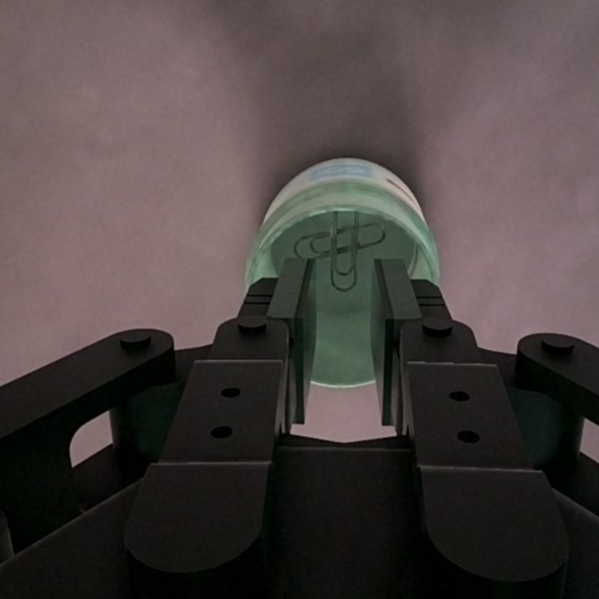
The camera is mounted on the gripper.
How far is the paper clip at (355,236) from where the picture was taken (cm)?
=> 19.8 cm
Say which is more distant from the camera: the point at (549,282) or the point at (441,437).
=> The point at (549,282)
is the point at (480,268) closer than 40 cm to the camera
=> Yes
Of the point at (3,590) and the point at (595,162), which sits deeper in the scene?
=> The point at (595,162)
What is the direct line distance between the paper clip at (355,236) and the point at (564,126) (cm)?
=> 6.5 cm
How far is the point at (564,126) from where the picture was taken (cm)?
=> 19.0 cm
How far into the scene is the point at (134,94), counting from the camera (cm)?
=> 19.4 cm
